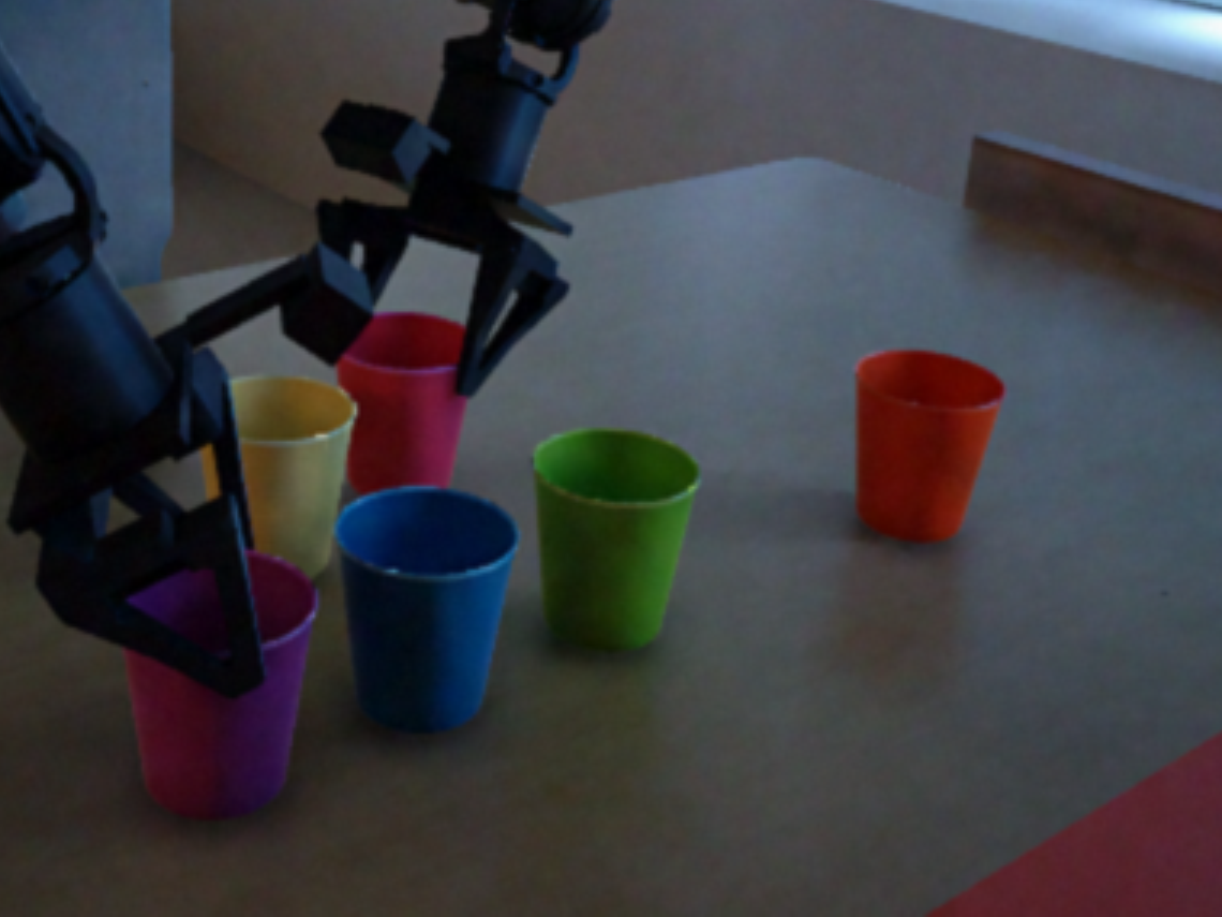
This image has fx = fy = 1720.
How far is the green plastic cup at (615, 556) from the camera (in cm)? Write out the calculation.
Actual span ≈ 10.3 cm
Edges: (615, 427), (615, 652)
Apparent span = 652 - 427 = 225 px
Distance = focal length · actual span / apparent span = 1720 · 10.3 / 225 = 78.7 cm
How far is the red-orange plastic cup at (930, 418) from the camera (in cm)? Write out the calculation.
Actual span ≈ 10.3 cm
Edges: (930, 350), (930, 542)
Apparent span = 542 - 350 = 192 px
Distance = focal length · actual span / apparent span = 1720 · 10.3 / 192 = 92.3 cm
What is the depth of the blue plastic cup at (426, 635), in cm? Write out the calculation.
Actual span ≈ 10.3 cm
Edges: (426, 485), (426, 733)
Apparent span = 733 - 485 = 248 px
Distance = focal length · actual span / apparent span = 1720 · 10.3 / 248 = 71.4 cm
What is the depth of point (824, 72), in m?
2.516
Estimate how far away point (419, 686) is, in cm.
69.6
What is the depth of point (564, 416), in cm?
101.1
